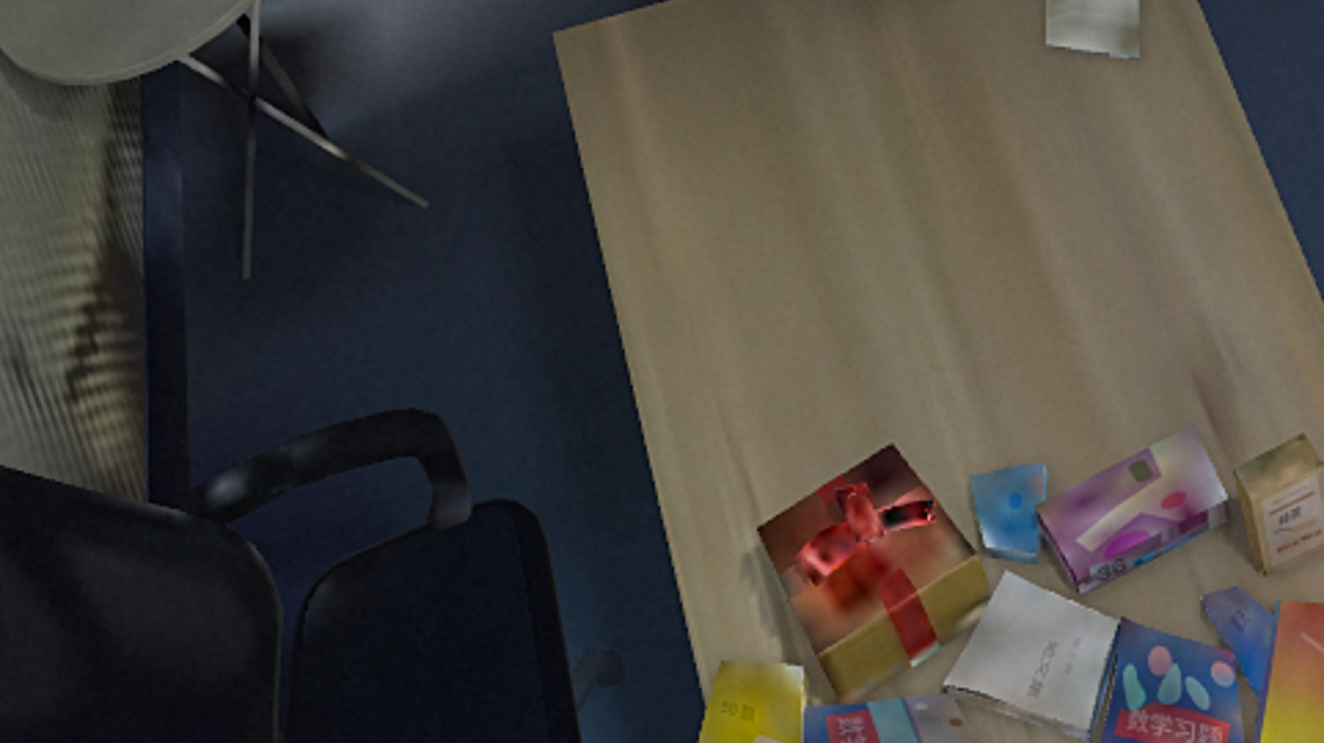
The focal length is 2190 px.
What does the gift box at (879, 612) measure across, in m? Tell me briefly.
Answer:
The gift box at (879, 612) is approximately 0.20 meters in width.
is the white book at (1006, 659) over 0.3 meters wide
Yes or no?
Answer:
No
